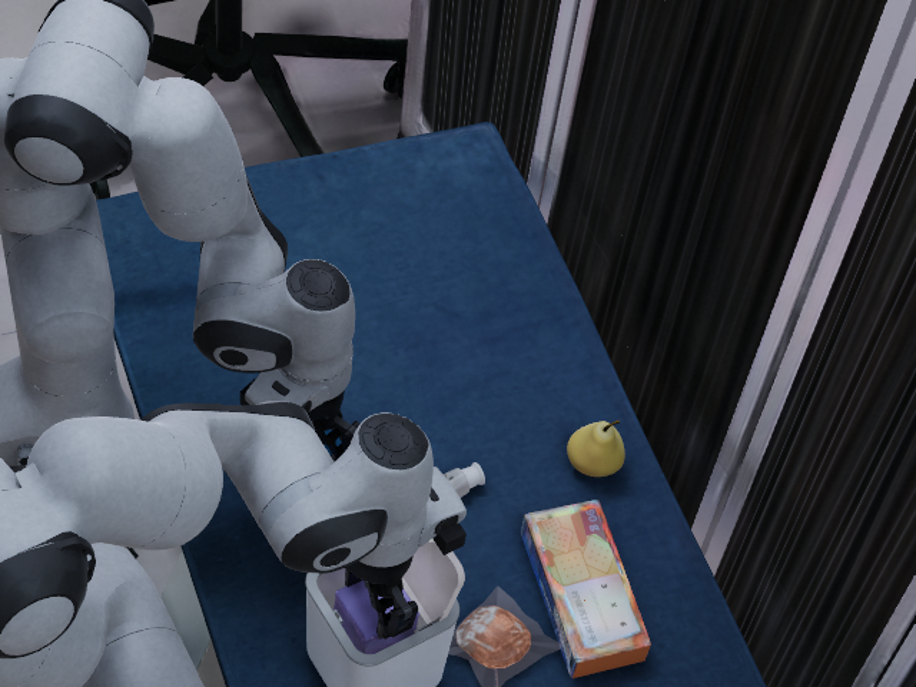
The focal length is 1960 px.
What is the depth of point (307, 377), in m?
2.221
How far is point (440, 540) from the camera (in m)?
2.052
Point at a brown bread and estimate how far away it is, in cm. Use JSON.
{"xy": [490, 654], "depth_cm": 230.1}
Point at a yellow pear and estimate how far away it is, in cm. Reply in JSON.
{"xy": [590, 454], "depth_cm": 242.4}
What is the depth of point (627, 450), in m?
2.509
